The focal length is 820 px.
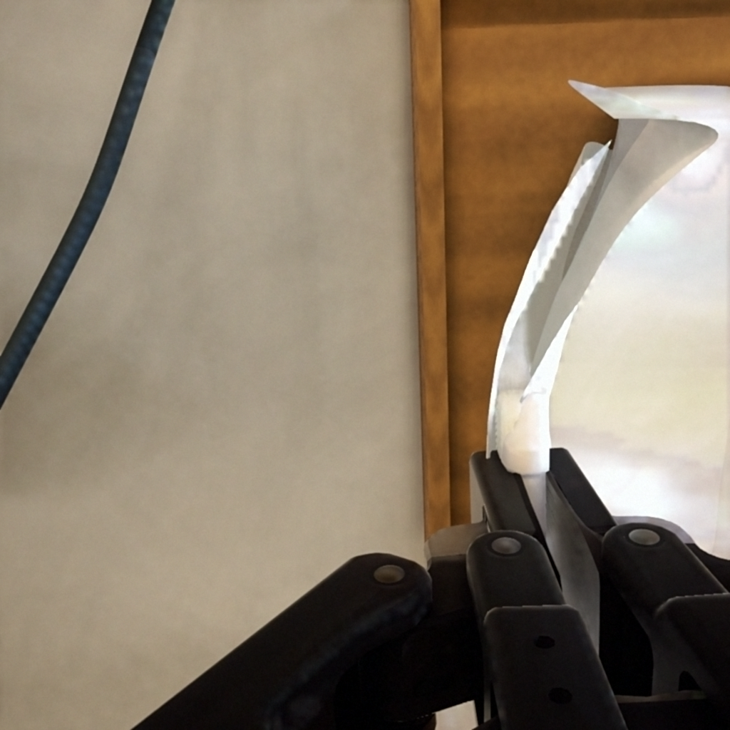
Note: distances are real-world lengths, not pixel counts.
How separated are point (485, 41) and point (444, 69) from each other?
0.055ft

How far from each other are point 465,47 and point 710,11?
0.085 metres

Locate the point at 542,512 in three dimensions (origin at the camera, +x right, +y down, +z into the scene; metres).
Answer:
(0.034, 0.028, 0.156)

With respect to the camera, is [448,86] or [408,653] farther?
[448,86]

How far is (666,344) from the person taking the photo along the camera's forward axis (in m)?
0.310

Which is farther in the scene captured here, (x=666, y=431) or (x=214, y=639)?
(x=214, y=639)

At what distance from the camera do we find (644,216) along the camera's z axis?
284mm

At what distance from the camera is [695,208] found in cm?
28.5

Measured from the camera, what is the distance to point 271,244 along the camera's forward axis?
1.015 feet

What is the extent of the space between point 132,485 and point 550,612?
263 millimetres

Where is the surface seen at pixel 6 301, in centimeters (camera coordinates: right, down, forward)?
(-13.6, -2.4, 31.2)

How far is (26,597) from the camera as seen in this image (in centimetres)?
34.6

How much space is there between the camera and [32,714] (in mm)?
362

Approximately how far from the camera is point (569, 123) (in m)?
0.293

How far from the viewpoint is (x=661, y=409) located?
316 mm

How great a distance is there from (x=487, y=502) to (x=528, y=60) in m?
0.196

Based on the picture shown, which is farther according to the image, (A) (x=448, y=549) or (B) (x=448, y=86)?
(B) (x=448, y=86)
